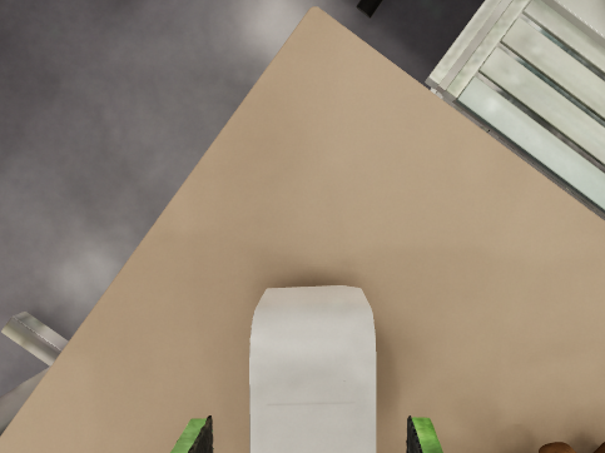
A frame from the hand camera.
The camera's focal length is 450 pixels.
* **the white digital clock at (315, 391) depth from viewpoint (centimetres):** 16.4
* **lens-to-point (360, 434) distance (centimetres):** 16.5
* **point (253, 122) depth value (centimetres):** 22.8
* **camera-to-point (70, 351) distance (centimetres):** 24.8
* **range the white digital clock at (315, 391) to point (360, 434) (centimetres):** 2.3
